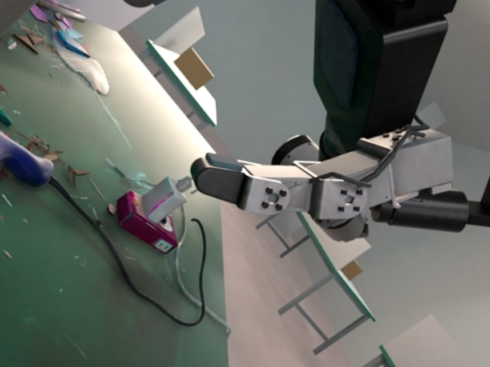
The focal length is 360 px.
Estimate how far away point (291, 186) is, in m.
0.197
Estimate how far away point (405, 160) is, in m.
0.216
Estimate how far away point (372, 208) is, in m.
0.700
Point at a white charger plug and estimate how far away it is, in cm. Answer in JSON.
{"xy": [173, 196], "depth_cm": 49.3}
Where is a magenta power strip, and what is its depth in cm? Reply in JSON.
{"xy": [148, 232], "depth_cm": 50.1}
